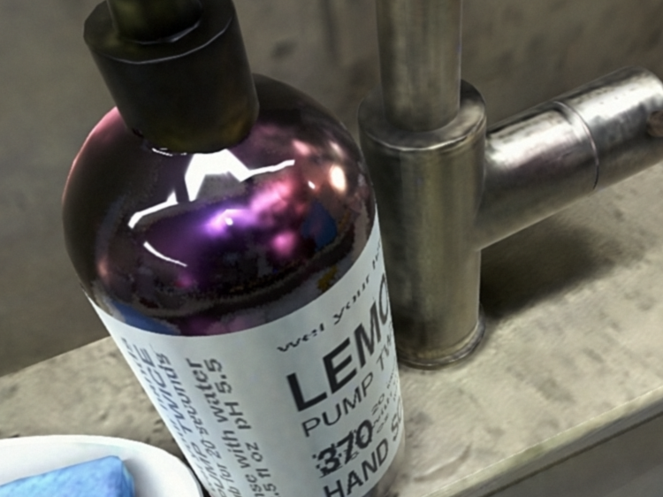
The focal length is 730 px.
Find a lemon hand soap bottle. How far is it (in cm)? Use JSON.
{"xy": [172, 194], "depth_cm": 14.4}
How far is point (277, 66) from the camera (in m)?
0.252
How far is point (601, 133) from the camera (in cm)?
24.6
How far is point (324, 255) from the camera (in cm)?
15.4
